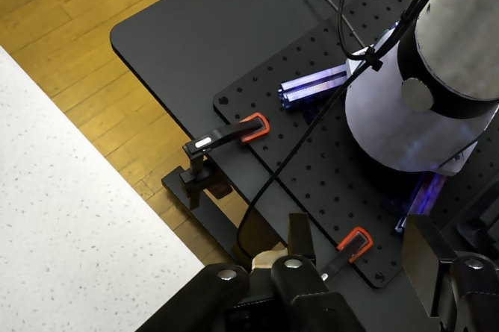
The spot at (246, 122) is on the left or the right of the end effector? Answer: left
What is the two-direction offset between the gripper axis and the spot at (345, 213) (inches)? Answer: right 2.0 inches, down 5.3 inches
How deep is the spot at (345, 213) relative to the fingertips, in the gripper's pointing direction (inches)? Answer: about 13.3 inches
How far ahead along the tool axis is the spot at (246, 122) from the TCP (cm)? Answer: about 36.2 centimetres
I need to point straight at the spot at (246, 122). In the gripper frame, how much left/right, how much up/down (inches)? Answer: left 2.5 inches, down 1.2 inches
